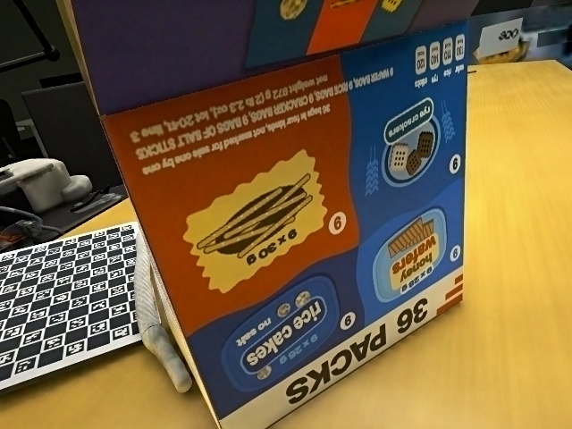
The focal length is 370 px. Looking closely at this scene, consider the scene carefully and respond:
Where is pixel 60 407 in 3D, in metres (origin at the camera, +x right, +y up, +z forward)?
(-0.183, -0.157, 0.299)

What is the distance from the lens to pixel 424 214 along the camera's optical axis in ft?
0.884

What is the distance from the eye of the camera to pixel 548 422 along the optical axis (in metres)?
0.234

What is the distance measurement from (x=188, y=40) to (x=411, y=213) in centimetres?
19.2

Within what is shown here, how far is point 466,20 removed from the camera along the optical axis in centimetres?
23.9

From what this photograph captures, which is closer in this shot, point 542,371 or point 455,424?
point 455,424

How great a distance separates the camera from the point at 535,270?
363mm

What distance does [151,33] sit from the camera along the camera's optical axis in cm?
11.3

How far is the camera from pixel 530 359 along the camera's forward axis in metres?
0.275

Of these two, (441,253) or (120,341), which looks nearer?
(441,253)

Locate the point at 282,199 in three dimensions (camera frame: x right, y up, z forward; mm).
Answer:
(-2, 8, 190)

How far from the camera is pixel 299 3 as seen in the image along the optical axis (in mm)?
139

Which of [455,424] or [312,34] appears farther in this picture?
[455,424]

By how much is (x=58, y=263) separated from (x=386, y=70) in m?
0.486

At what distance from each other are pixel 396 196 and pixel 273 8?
0.149 m

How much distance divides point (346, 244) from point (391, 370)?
0.401 feet

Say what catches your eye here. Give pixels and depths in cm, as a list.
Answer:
- white flexible tube [150,328]: 33.1 cm

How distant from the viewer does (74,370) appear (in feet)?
1.096
